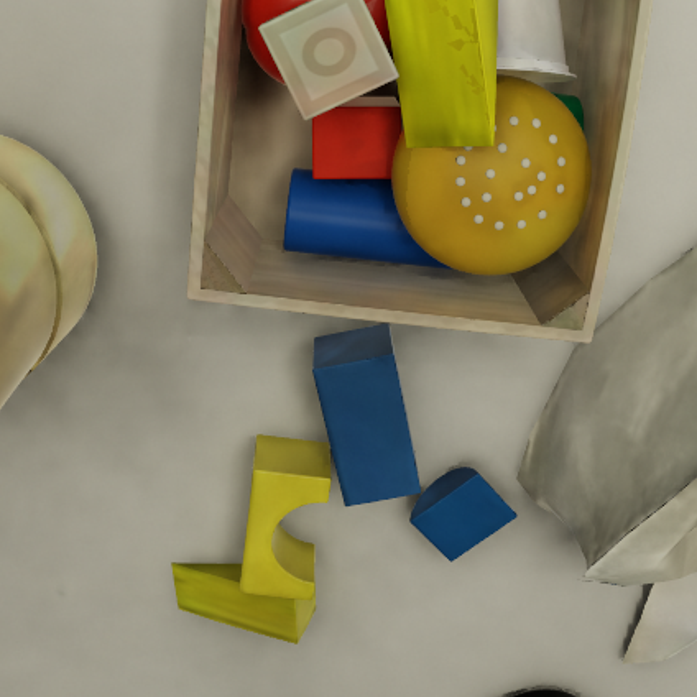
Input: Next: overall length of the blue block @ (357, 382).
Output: 6.6 cm.
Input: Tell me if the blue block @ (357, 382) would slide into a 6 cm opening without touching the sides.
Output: Yep.
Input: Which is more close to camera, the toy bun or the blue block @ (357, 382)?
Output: The toy bun.
